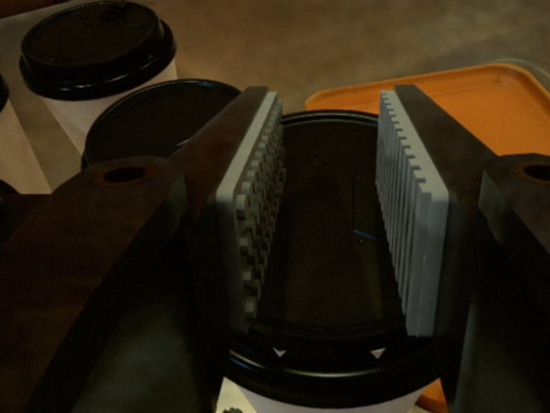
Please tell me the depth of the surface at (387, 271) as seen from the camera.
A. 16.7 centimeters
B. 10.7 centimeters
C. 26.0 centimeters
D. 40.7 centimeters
B. 10.7 centimeters

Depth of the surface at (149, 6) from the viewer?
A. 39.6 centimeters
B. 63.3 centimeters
B. 63.3 centimeters

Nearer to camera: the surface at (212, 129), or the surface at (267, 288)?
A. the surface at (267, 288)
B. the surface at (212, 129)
B. the surface at (212, 129)

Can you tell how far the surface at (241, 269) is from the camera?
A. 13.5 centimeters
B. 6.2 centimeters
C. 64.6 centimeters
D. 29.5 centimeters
B. 6.2 centimeters

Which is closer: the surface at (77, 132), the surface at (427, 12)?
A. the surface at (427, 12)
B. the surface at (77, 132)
B. the surface at (77, 132)

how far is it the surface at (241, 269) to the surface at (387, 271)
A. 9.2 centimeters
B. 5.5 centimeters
B. 5.5 centimeters

